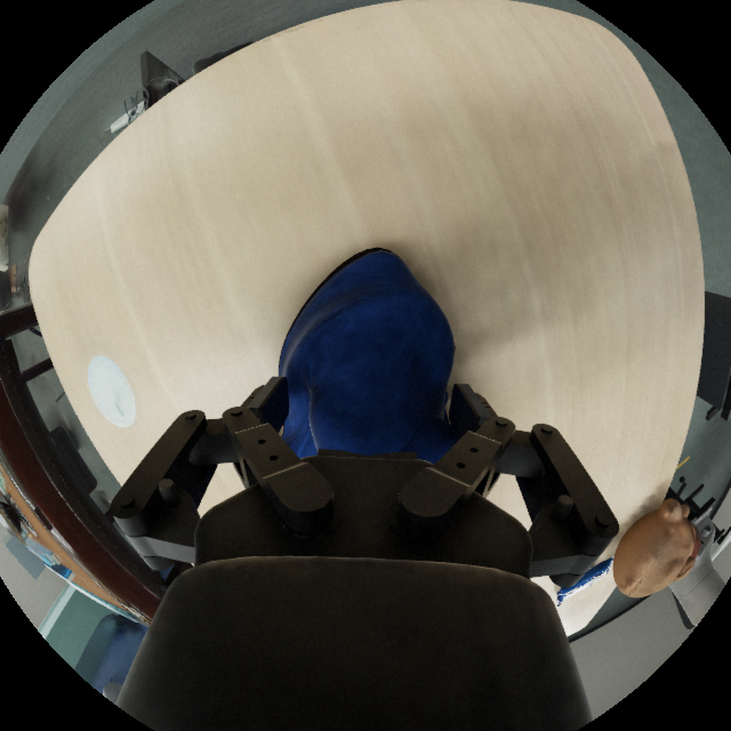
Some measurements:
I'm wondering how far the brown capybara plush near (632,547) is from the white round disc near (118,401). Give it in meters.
0.625 meters
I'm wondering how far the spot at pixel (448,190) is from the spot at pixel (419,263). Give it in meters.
0.049 meters
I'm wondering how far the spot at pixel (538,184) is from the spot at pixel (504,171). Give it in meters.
0.025 meters
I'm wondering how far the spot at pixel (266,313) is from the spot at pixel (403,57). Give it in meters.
0.196 meters
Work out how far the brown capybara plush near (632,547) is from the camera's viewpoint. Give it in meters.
0.216 meters
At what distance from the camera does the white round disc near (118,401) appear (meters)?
0.198 meters
